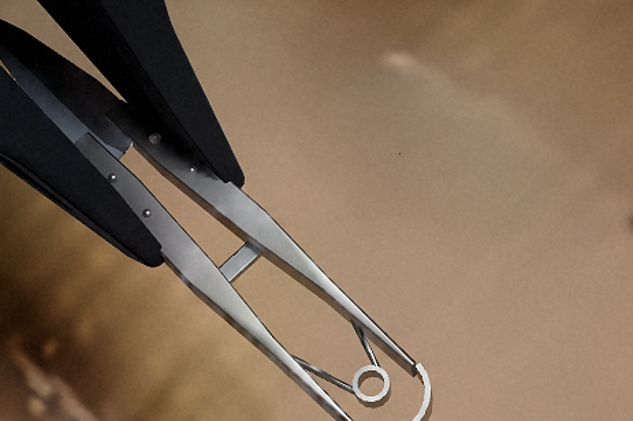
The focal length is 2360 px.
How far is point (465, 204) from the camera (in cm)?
46.7
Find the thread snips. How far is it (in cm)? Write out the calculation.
Location: (75, 92)
Edges: (169, 267), (244, 191)
Size in the image = √((244 - 169)² + (267 - 191)²) = 107 px
Physical size ≈ 1.7 cm
Distance from the camera = focal length × physical size / size in the image = 2360 × 1.7 / 107 = 37.5 cm
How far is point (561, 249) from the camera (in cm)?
46.4
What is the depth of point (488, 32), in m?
0.478
